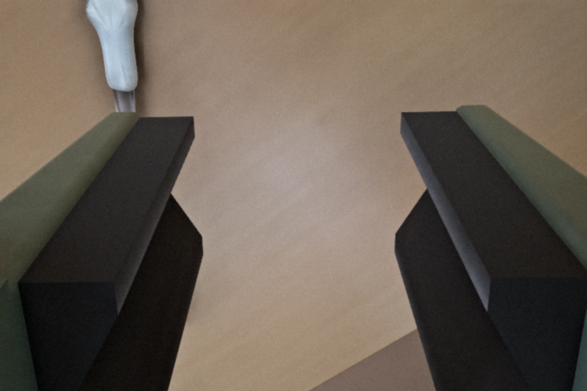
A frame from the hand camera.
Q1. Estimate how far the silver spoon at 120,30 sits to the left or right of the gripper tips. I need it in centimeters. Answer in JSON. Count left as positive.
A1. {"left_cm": 6.4}

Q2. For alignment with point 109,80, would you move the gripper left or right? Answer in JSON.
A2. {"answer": "left"}

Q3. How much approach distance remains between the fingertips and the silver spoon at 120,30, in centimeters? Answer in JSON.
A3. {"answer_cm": 17.7}

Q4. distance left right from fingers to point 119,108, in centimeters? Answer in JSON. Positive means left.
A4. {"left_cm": 6.7}

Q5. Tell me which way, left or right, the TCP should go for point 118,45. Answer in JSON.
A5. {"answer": "left"}

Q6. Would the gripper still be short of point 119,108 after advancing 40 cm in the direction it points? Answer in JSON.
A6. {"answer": false}

